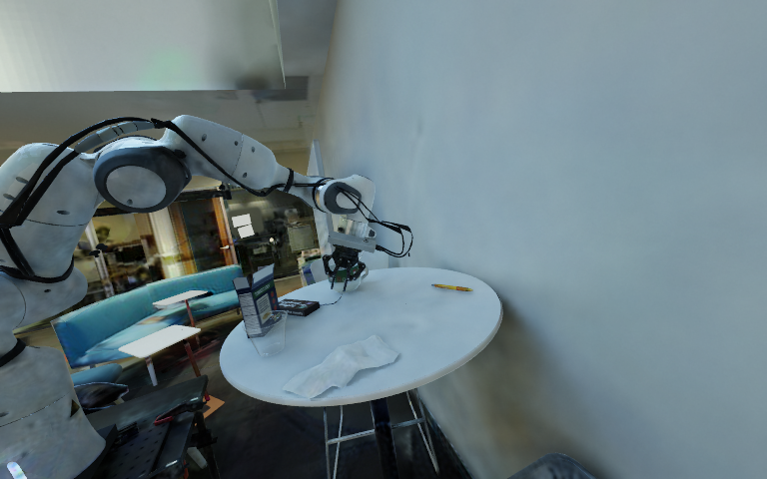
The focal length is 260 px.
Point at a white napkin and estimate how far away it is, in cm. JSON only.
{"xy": [355, 355], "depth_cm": 47.4}
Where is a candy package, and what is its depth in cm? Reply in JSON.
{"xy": [304, 305], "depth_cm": 77.9}
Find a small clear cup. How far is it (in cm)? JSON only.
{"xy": [261, 336], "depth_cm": 54.2}
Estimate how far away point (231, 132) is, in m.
0.504
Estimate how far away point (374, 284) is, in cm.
94.6
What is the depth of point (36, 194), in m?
0.308
